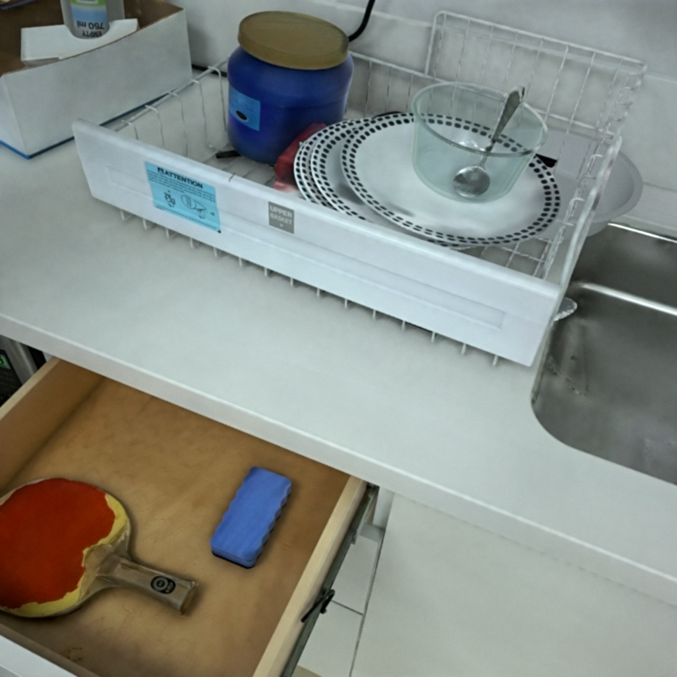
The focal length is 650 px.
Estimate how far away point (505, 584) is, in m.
0.713
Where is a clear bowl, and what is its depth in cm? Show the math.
Position in the image: (450, 144)
Edges: (412, 142), (546, 142)
Span in pixels = 546 − 412 = 134 px
Physical span ≈ 14.6 cm
Distance from the camera = focal length × physical span / span in pixels = 650 × 14.6 / 134 = 70.8 cm
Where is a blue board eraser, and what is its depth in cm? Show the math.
Position in the image: (258, 495)
Edges: (228, 561), (272, 472)
Span in pixels = √((272 − 228)² + (561 − 472)²) = 99 px
Physical span ≈ 10.8 cm
Distance from the camera = focal length × physical span / span in pixels = 650 × 10.8 / 99 = 70.9 cm
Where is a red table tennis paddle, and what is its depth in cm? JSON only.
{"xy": [89, 534], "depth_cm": 70.0}
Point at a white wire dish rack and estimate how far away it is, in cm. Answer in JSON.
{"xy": [260, 211], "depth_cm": 67.6}
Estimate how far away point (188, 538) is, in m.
0.717
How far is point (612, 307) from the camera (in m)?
0.969
